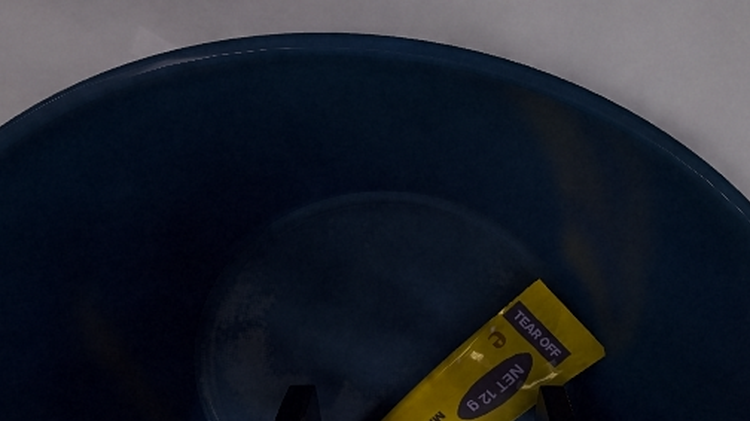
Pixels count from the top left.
The spot at (527, 18) is located eleven centimetres from the end effector's fingertips.
